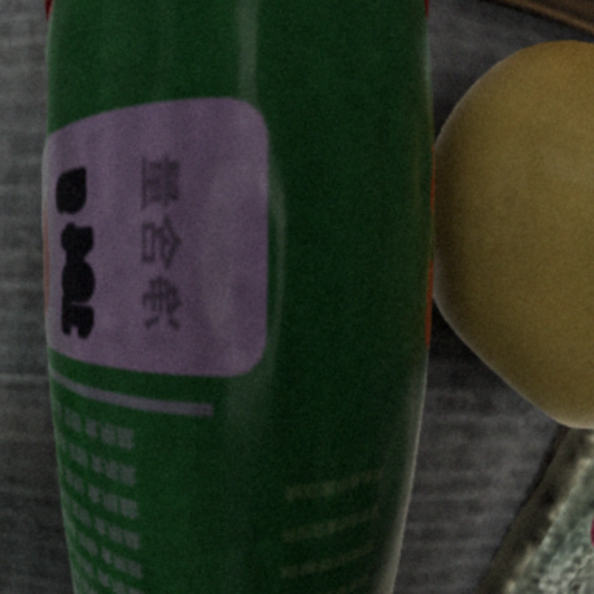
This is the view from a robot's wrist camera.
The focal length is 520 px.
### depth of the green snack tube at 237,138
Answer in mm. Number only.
55

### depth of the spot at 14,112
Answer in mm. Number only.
110

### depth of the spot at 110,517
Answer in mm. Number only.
62

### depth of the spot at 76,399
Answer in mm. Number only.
64

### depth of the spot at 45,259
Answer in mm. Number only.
69

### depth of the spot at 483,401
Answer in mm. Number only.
134

